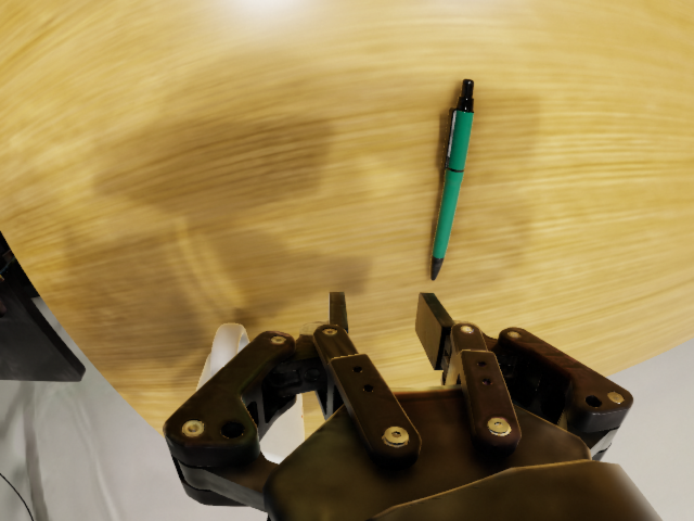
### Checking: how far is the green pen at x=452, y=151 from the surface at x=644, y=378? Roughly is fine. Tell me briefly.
Best guess: 66 cm.

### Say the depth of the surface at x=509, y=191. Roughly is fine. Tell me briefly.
Close to 22 cm.

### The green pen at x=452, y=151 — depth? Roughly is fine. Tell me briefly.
Looks like 19 cm.

